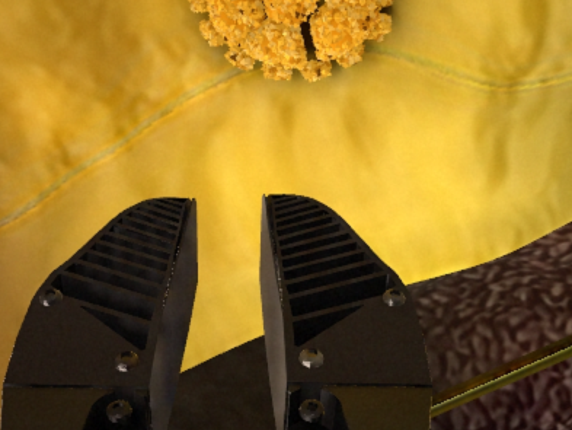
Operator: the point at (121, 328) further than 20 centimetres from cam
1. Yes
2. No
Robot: 2. No
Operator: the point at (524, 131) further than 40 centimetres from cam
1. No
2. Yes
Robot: 1. No
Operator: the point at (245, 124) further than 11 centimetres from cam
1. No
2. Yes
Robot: 2. Yes
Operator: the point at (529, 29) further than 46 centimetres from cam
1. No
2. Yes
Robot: 1. No
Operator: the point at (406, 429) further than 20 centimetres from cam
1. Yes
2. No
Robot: 2. No
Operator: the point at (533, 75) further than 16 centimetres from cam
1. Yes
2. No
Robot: 1. Yes
